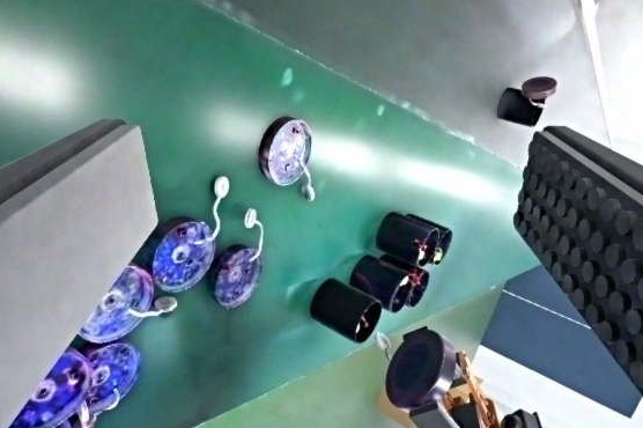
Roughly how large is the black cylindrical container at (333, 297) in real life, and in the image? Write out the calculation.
Actual size ~ 9.3 cm
Edges: (314, 295), (376, 326)
Size in the image = sqrt((376 - 314)**2 + (326 - 295)**2) = 69 px
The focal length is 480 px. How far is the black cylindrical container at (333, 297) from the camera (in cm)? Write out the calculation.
Depth = focal length * actual size / size in the image = 480 * 9.3 / 69 = 64.7 cm
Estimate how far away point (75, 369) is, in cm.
32.6
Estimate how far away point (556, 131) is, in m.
0.087
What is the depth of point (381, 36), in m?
0.519
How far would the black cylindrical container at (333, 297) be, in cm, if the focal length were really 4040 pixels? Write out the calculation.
Depth = focal length * actual size / size in the image = 4040 * 9.3 / 69 = 544.5 cm
